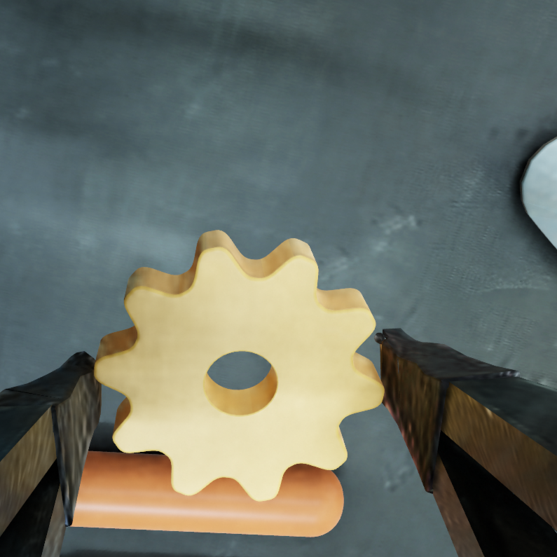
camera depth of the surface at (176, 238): 19.6 cm
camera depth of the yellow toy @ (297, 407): 14.5 cm
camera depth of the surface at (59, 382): 13.0 cm
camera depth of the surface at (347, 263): 20.4 cm
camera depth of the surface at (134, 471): 20.4 cm
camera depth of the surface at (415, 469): 23.1 cm
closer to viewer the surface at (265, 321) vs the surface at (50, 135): the surface at (265, 321)
